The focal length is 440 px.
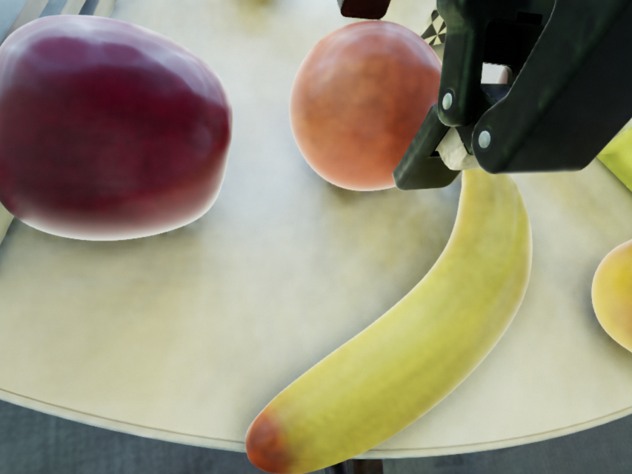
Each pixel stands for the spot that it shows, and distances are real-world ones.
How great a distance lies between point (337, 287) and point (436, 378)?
61 mm

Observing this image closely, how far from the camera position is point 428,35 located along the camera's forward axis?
10.89 inches

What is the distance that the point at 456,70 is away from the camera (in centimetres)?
11.4

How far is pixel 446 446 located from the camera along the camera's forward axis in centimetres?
17.2

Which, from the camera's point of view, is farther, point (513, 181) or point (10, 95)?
point (513, 181)

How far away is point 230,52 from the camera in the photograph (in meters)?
0.246

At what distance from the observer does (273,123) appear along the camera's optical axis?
0.230 meters

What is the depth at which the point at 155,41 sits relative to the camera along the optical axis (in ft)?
0.459

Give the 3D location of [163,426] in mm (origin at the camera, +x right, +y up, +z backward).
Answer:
(-53, -66, -155)

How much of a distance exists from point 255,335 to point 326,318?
30 mm

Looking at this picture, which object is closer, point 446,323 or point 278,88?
point 446,323

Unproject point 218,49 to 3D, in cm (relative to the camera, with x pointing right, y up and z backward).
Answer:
(-5.3, 10.3, -24.6)

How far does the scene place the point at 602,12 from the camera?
0.244 feet

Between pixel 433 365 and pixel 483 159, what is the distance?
0.074 meters

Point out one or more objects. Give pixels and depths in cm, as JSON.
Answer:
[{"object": "yellow banana", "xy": [475, 292], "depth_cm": 16.0}, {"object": "red apple", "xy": [63, 169], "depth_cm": 12.6}]

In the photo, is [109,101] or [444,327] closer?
[109,101]

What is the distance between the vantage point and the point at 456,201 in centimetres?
23.2

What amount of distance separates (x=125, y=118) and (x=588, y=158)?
0.122m
